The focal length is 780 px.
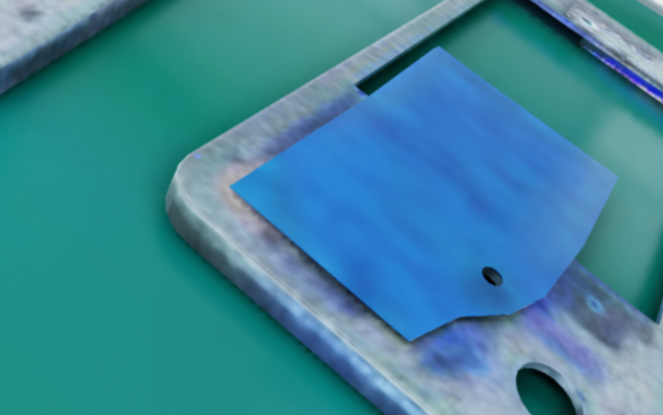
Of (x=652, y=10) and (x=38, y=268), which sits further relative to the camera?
(x=652, y=10)

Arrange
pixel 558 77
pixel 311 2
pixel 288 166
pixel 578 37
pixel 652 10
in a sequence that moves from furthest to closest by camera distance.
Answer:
1. pixel 652 10
2. pixel 578 37
3. pixel 558 77
4. pixel 311 2
5. pixel 288 166

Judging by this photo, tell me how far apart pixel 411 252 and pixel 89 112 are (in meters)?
0.05

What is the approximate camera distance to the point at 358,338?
0.10 m

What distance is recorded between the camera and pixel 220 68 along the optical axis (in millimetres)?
138

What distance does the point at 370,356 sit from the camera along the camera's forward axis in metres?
0.10

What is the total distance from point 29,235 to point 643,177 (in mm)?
136

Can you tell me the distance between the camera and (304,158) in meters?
0.12

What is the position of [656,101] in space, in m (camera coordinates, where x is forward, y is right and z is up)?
(0.213, 0.088, 0.029)

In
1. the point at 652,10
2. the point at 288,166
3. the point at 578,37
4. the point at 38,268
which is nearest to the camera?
the point at 38,268

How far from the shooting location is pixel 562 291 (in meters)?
0.13

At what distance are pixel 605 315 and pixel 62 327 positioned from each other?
0.274 feet

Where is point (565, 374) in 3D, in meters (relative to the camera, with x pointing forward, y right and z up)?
(0.113, 0.033, -0.024)

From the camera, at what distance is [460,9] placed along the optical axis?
0.18 meters

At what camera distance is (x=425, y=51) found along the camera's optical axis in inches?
6.92

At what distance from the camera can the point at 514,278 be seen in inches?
4.76

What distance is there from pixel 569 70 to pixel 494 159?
2.89 inches

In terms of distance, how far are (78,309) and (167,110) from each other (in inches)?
1.64

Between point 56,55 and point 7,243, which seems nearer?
point 7,243

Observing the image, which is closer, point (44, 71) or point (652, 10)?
point (44, 71)

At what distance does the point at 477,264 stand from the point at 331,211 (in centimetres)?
2.4

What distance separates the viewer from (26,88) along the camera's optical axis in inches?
4.48

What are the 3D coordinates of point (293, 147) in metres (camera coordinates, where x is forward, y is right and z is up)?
(0.119, -0.006, 0.009)
